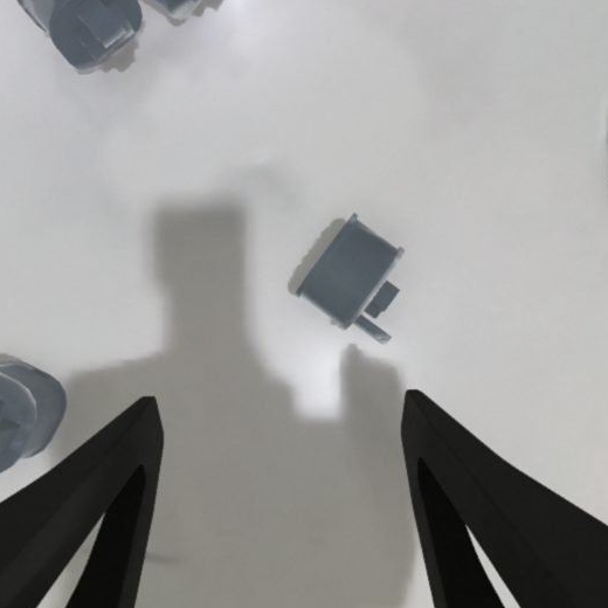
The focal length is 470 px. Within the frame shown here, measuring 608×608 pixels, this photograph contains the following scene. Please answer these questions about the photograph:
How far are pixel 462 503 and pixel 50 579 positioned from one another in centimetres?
6.1

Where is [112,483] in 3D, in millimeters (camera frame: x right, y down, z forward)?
(-33, 31, 82)

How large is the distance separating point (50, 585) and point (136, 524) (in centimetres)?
3.1

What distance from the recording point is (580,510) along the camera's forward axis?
0.063 m

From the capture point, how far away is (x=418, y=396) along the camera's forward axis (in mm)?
102

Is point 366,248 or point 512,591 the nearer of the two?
point 512,591

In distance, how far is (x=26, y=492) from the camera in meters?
0.069

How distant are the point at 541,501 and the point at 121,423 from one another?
0.239ft

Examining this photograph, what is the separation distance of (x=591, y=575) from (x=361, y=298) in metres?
0.092

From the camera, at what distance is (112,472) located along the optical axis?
8.2 centimetres

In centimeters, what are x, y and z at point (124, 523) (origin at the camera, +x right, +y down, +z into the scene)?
(-3.5, 4.3, 9.3)

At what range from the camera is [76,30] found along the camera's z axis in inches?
5.82

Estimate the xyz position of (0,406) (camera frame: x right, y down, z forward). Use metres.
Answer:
(-0.092, 0.031, 0.143)

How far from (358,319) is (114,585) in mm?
92

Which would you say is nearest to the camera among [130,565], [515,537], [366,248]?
[515,537]

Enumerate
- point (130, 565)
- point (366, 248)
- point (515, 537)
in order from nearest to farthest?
point (515, 537) < point (130, 565) < point (366, 248)

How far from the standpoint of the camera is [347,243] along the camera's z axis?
138 millimetres

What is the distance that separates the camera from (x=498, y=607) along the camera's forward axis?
86 mm

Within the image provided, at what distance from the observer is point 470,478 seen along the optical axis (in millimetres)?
72

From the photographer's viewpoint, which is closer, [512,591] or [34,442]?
[512,591]

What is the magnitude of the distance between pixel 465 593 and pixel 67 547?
68 mm

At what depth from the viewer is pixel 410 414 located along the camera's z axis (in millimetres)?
104

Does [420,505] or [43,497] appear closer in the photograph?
[43,497]
